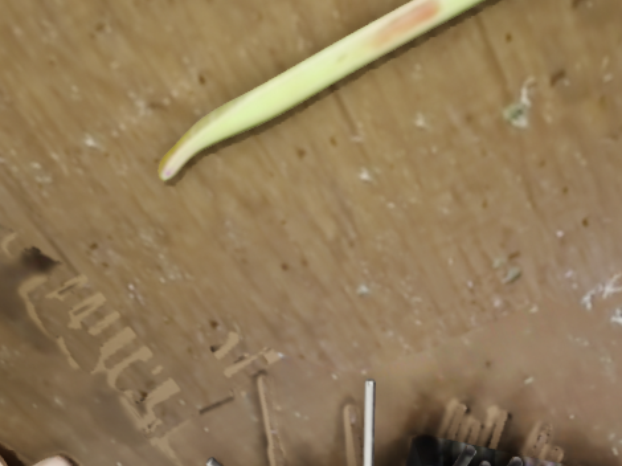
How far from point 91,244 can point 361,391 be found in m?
0.077

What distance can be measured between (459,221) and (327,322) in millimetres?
41

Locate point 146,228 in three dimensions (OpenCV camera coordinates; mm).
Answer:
(-38, -1, 130)

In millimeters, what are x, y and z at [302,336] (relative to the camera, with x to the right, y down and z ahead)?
(-2, 26, 140)

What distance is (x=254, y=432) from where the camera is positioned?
152mm

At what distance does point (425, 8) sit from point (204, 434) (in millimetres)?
120

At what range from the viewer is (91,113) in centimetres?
12.0

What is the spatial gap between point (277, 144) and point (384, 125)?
0.077 ft

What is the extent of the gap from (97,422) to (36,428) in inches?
0.68

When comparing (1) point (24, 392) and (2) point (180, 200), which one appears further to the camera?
(1) point (24, 392)

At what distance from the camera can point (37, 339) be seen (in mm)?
142

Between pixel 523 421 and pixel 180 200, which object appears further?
pixel 523 421

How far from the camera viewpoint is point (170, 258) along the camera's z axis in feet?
0.435

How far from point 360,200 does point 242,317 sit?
42 millimetres

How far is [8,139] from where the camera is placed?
12.3 centimetres

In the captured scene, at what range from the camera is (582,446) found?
0.150 m

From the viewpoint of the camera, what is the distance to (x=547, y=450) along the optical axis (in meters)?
0.151

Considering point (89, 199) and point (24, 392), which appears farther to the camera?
point (24, 392)

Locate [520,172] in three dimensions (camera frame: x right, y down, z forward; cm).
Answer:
(4.7, -1.3, 12.2)

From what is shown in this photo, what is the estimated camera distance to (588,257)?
12.9 centimetres

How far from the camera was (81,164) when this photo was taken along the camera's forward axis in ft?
0.409
